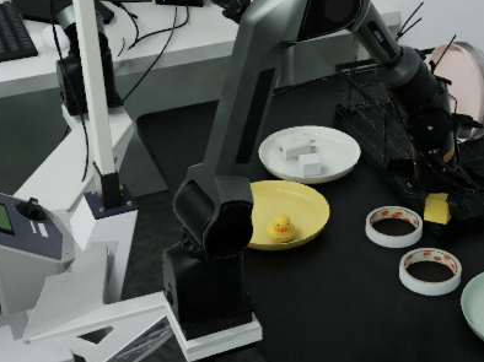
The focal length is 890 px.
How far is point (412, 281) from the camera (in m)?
1.304
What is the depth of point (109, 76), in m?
1.520
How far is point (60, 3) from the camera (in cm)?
143.4
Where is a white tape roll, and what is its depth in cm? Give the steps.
Location: (437, 288)
Opposite edges: (399, 271), (461, 271)
Size in pixels = 461 - 399 = 62 px
Physical size ≈ 9.3 cm
Depth = focal length * physical size / size in pixels = 890 * 9.3 / 62 = 133.5 cm
